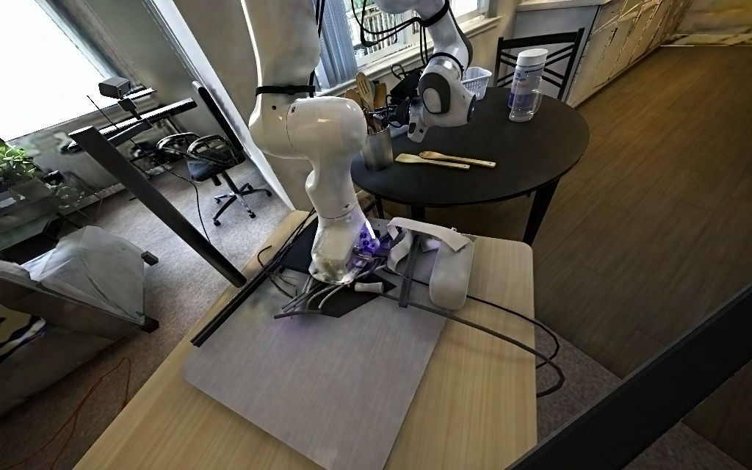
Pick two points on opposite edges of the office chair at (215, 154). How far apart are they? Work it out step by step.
Actual size: about 46.6 cm
Edges: (189, 171), (238, 140)
Apparent size = sqrt((238 - 189)^2 + (171 - 140)^2) = 58 px
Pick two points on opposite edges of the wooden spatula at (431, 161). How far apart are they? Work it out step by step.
Actual size: about 29.7 cm
Edges: (397, 157), (469, 167)
Apparent size = sqrt((469 - 397)^2 + (167 - 157)^2) = 73 px
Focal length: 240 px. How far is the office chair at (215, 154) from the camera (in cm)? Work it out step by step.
Depth = focal length * actual size / apparent size = 240 * 46.6 / 58 = 192.8 cm
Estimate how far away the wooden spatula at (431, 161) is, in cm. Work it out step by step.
Depth = focal length * actual size / apparent size = 240 * 29.7 / 73 = 97.6 cm
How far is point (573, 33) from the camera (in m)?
1.362
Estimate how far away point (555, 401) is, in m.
0.973
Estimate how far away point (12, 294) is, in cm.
102.7
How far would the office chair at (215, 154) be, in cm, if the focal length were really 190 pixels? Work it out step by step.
Depth = focal length * actual size / apparent size = 190 * 46.6 / 58 = 152.7 cm
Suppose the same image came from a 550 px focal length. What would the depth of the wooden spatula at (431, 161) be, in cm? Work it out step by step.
Depth = focal length * actual size / apparent size = 550 * 29.7 / 73 = 223.8 cm
